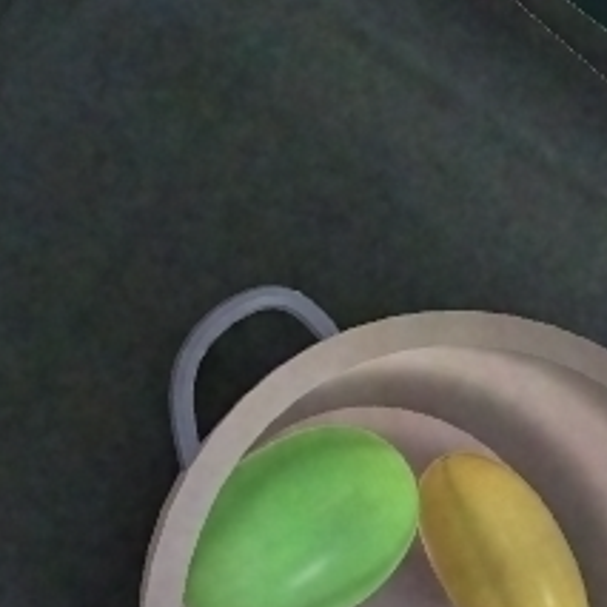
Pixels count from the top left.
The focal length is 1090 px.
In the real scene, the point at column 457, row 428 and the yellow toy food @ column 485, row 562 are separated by 0.043 m, point to point.
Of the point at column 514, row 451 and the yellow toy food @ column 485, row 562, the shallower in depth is the yellow toy food @ column 485, row 562.
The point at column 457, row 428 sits 0.265 m from the camera.
